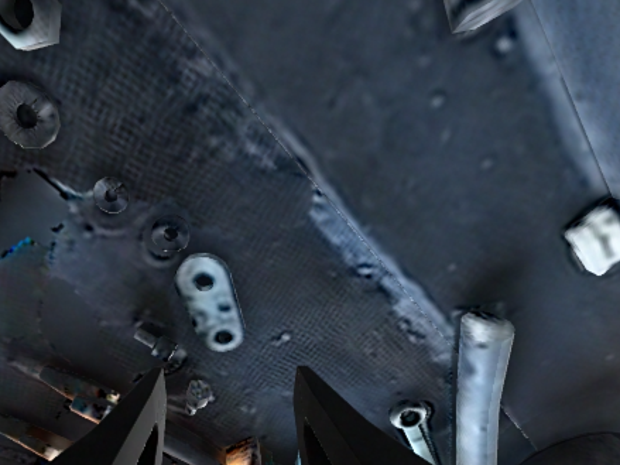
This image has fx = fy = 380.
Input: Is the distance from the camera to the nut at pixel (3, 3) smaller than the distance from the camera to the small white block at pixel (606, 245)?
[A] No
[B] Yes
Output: B
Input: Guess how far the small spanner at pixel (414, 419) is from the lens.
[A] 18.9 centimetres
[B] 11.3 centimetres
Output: A
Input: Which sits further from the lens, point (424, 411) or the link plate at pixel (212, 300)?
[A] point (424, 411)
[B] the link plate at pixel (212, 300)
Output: A
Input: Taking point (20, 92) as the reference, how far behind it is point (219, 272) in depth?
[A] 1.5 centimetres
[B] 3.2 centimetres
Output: B
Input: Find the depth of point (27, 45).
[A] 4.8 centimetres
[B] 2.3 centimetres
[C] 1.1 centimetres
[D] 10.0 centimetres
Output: D
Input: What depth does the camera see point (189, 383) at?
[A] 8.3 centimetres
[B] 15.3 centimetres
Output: B
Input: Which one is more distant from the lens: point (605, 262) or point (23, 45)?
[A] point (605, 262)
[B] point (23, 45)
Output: A
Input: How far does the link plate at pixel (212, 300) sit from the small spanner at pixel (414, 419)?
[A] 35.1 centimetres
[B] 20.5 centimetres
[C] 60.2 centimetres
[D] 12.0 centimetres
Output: D
